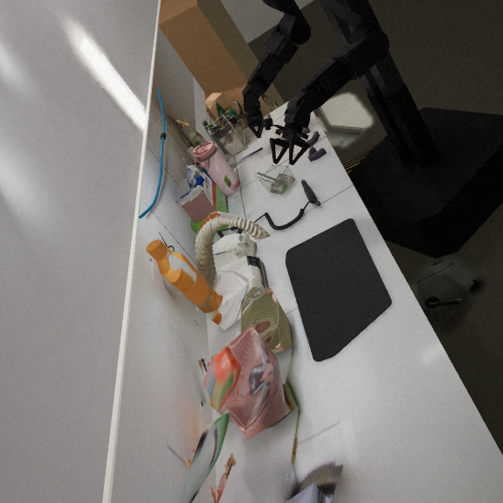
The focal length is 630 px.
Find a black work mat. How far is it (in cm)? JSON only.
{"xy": [329, 314], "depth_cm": 174.4}
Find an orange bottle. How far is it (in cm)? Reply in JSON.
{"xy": [196, 284], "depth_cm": 185.7}
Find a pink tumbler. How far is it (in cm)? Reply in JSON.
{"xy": [223, 172], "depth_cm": 252.4}
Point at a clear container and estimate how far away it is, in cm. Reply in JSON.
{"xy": [277, 173], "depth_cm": 242.0}
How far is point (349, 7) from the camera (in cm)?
190.5
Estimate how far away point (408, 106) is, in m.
2.389
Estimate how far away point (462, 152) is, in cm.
246.7
